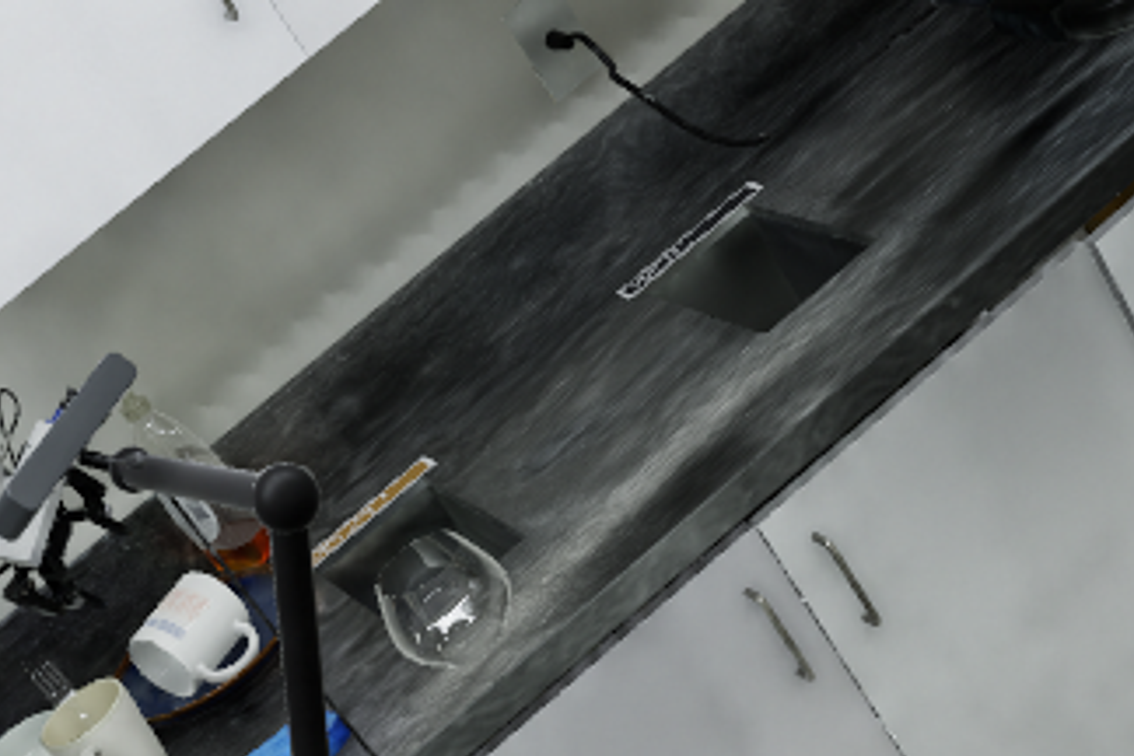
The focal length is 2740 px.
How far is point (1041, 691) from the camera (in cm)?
264.0
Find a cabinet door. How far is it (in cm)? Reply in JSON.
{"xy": [1016, 575], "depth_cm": 259.0}
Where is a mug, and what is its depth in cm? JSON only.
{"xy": [92, 754], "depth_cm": 250.7}
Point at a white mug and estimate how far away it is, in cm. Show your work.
Pixel: (208, 621)
Opposite edges: (154, 682), (237, 598)
Size in pixels = √((237 - 154)² + (682 - 598)²) = 118 px
True size ≈ 12.1 cm
Depth = focal length · true size / size in pixels = 2740 · 12.1 / 118 = 281.0 cm
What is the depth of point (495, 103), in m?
2.920
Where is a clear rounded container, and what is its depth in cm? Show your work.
Pixel: (439, 579)
Opposite edges: (397, 647), (487, 556)
Size in pixels = √((487 - 397)² + (647 - 556)²) = 128 px
True size ≈ 11.3 cm
Depth = focal length · true size / size in pixels = 2740 · 11.3 / 128 = 241.9 cm
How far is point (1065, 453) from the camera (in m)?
2.572
